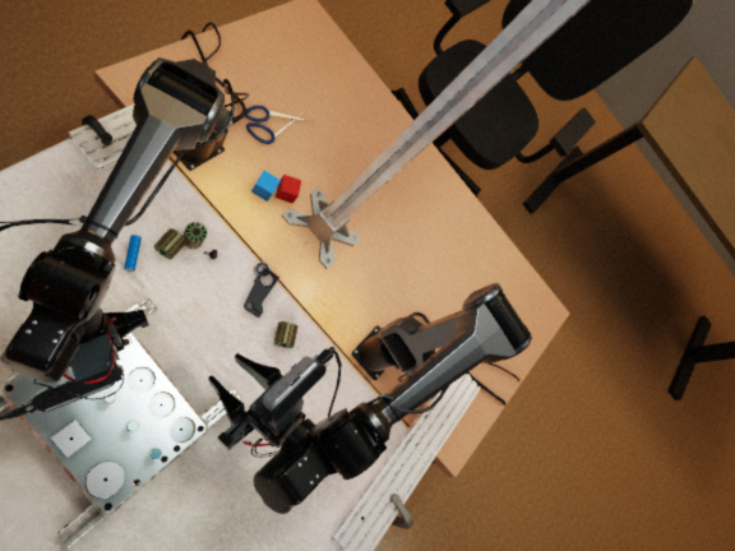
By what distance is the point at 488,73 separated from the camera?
615 millimetres

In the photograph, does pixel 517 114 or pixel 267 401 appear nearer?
pixel 267 401

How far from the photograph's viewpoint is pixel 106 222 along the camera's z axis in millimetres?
534

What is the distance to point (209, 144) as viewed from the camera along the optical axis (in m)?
0.960

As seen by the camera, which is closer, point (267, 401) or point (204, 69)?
point (267, 401)

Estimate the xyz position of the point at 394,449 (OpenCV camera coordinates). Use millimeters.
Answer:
(57, 362, 1019)

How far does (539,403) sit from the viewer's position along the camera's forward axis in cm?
221.5

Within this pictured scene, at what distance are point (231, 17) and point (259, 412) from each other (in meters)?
1.925

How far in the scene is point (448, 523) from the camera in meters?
1.848

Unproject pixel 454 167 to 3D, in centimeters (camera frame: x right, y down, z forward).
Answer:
(39.8, -49.0, 222.8)

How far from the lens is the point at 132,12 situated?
1.839m

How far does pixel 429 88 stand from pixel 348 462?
4.922 feet

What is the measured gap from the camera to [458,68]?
1.865 metres

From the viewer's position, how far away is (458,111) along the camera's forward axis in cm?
66.1

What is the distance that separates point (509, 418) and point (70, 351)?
75.02 inches

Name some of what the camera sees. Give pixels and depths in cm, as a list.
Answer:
- black bracket (260, 295): 96.8 cm

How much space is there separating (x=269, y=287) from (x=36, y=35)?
1.409 meters
